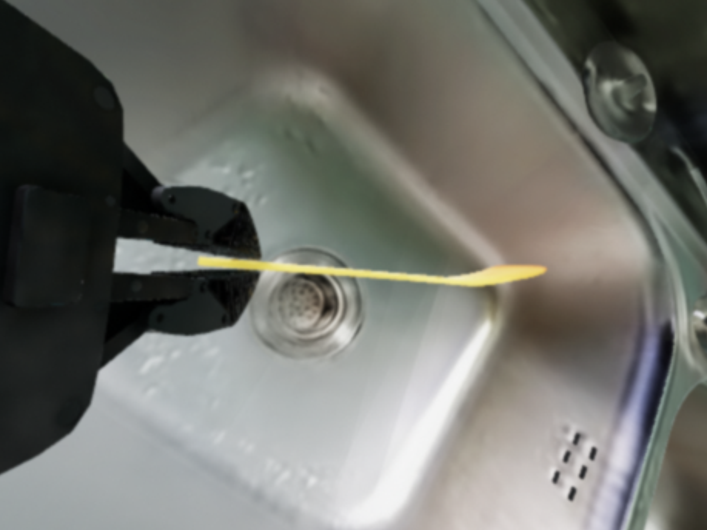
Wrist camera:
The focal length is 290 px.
Seen from the camera, the yellow spatula at (513, 275) lies at a depth of 261 millimeters.
Looking at the grey oval disc at (623, 79) and the point at (546, 359), what sits nearer the lens is the grey oval disc at (623, 79).
The point at (379, 315) appears at a camera distance of 309 millimeters.
The camera is separated from the point at (221, 42) by 211 millimeters.
From where the picture was taken, the point at (559, 513) is about 187 millimeters away.
Of the point at (145, 74) and the point at (291, 125), the lower depth value goes to the point at (145, 74).
Along the camera's viewing axis, the point at (575, 413) is 218 millimeters out.
